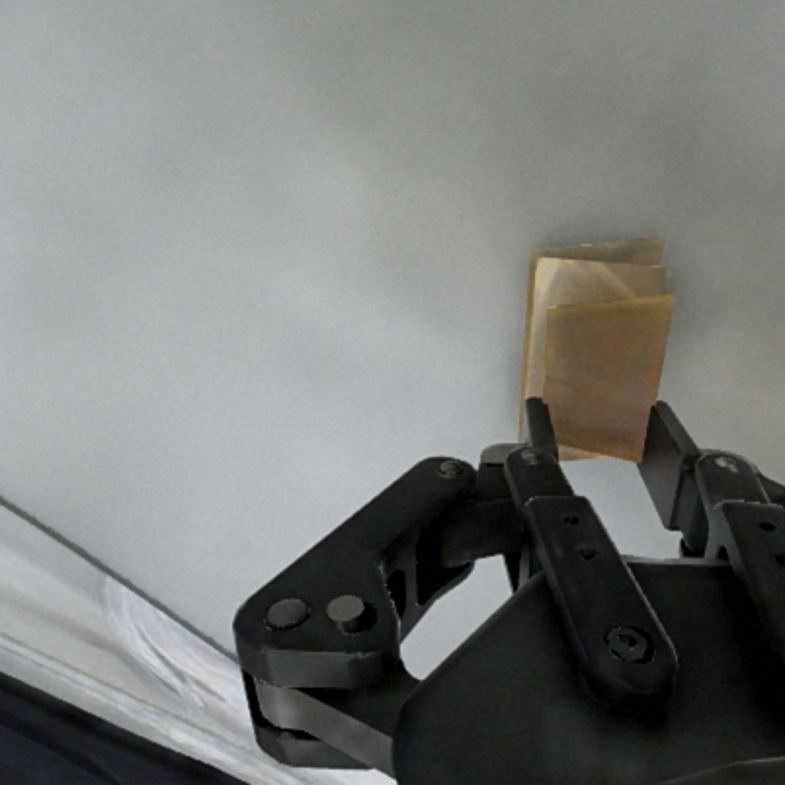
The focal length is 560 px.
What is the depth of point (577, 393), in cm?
15.8
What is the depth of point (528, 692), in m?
0.072
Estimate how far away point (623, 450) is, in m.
0.165
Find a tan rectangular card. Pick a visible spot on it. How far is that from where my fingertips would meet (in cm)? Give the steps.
Where the fingertips would meet: pixel (592, 427), depth ≈ 17.0 cm
Tan rectangular card: pixel (614, 336), depth ≈ 15.1 cm
Ahead = object depth − fingertip depth = 15.1 − 17.0 = -1.9 cm
Right of the fingertips ≈ 0.2 cm
Down from the fingertips ≈ -2.4 cm
Total distance = √(ahead² + right² + down²) = √((-1.9)² + 0.2² + (-2.4)²) = 3.1 cm
